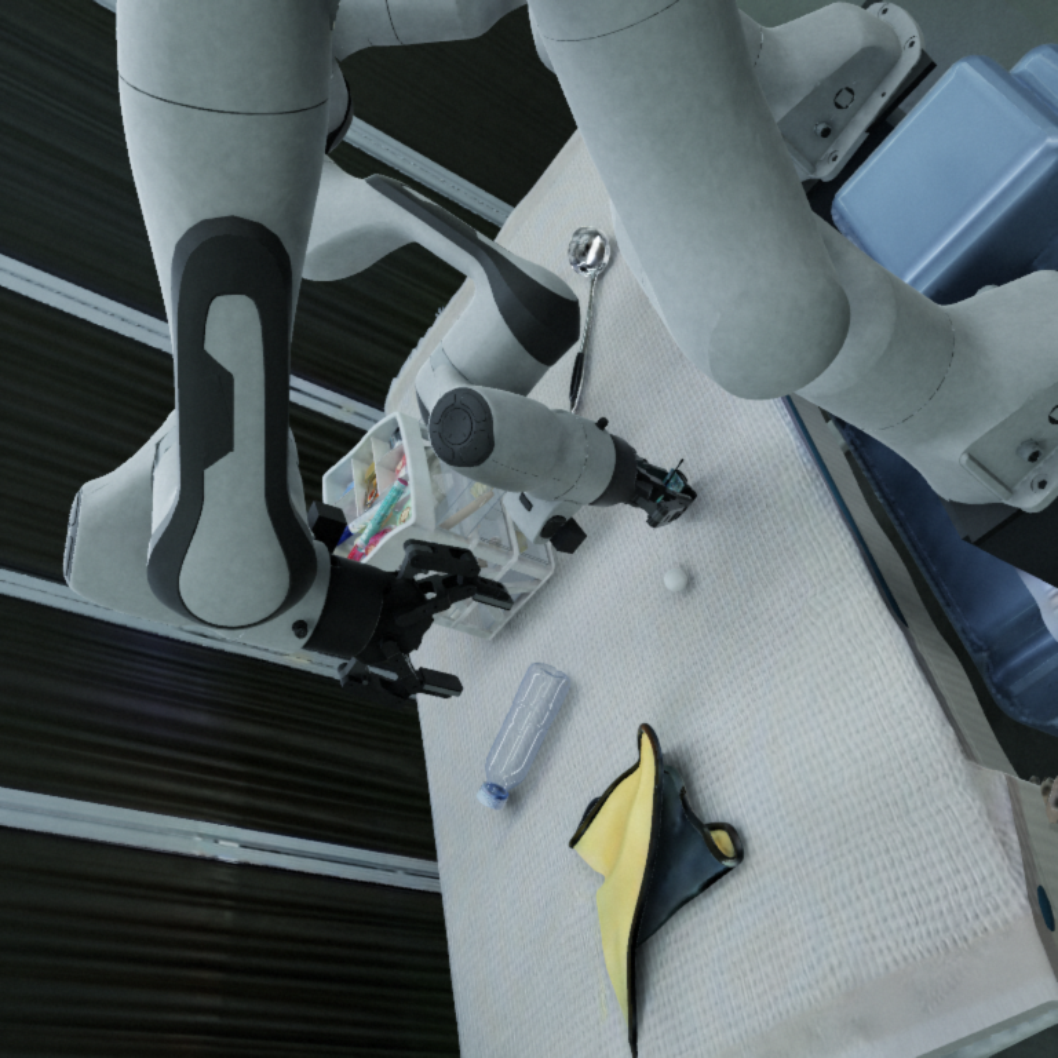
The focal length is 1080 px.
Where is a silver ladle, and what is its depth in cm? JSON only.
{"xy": [587, 240], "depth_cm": 153.8}
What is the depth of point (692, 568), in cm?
117.3
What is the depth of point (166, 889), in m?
1.587
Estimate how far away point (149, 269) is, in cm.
203.9
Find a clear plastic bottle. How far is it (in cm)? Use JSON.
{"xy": [533, 703], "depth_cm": 125.5}
